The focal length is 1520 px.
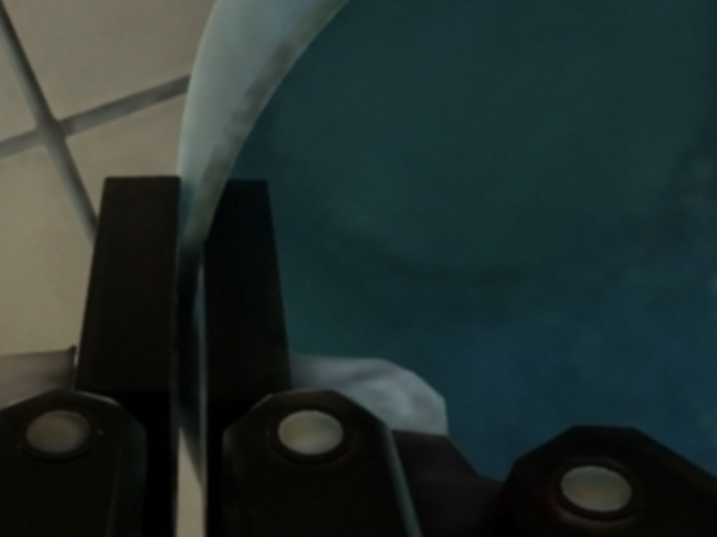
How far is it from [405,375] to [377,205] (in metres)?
0.09

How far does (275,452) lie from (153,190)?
0.144ft

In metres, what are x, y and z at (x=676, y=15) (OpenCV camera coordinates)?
(0.041, -0.033, 0.200)

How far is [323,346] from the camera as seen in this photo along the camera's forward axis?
19.7 centimetres

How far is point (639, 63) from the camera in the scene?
20.3cm

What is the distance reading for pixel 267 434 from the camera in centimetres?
10.5

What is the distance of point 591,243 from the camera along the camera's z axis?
0.21 metres

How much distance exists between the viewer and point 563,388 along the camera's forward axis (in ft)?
0.68

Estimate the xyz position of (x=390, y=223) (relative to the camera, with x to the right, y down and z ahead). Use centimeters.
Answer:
(0.4, -0.6, 20.7)

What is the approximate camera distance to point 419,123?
0.20 metres

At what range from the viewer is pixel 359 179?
202 mm

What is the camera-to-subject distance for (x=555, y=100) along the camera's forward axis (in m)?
0.20

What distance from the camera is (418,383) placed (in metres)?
0.12

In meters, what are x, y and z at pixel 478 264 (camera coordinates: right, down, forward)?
(0.016, -0.001, 0.213)
